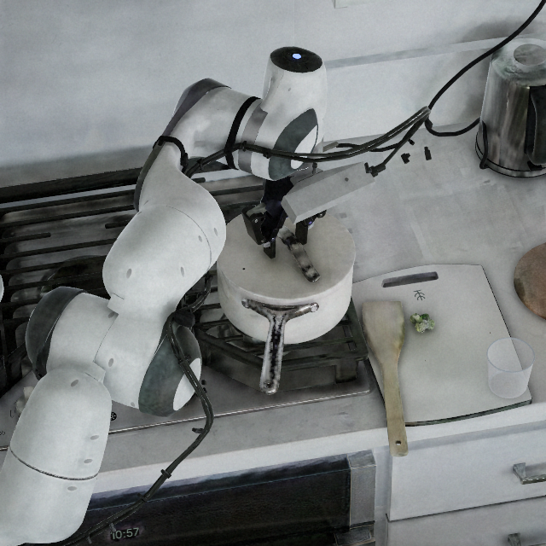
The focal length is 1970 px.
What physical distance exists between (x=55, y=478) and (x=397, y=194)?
3.503 feet

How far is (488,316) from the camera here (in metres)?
2.958

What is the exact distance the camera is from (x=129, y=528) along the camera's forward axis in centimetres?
286.8

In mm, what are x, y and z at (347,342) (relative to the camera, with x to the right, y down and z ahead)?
(109, 102, 2876)

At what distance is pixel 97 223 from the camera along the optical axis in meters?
3.149

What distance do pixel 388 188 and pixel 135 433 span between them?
2.119ft

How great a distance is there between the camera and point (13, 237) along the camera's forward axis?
3038 millimetres

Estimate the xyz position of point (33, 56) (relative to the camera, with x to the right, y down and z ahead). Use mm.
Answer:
(-368, -332, 3025)

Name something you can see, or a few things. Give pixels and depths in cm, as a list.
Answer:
- wooden spatula (384, 328): 293.2 cm
- hob grate (10, 325): 291.4 cm
- saucepan (269, 328): 274.3 cm
- small clear cup (505, 377): 279.9 cm

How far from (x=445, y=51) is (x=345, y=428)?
28.01 inches

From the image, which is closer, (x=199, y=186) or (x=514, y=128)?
(x=199, y=186)

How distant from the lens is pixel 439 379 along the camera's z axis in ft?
9.406

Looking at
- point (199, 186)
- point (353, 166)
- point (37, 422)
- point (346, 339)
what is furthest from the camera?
point (346, 339)

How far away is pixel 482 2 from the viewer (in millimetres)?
3153

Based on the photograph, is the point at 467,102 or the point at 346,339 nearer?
the point at 346,339

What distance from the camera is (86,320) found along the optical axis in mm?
2325

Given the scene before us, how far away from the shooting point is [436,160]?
10.583 ft

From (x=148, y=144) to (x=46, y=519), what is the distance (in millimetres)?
1034
